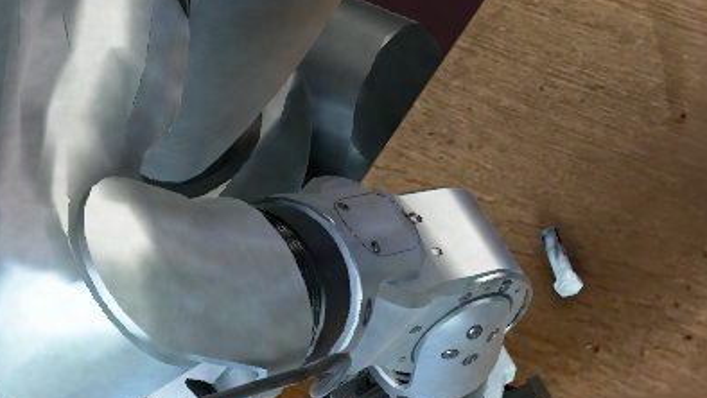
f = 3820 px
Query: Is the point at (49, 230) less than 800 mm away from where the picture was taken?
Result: No.
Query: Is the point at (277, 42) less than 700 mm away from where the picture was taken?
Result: No.
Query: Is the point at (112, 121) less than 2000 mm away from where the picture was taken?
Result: Yes.
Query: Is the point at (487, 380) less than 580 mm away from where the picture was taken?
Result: No.
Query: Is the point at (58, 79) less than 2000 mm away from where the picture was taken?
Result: Yes.
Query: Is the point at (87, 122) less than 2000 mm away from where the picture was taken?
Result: Yes.
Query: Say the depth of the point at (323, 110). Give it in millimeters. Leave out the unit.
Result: 1710
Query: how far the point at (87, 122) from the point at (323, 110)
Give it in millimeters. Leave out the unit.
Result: 558
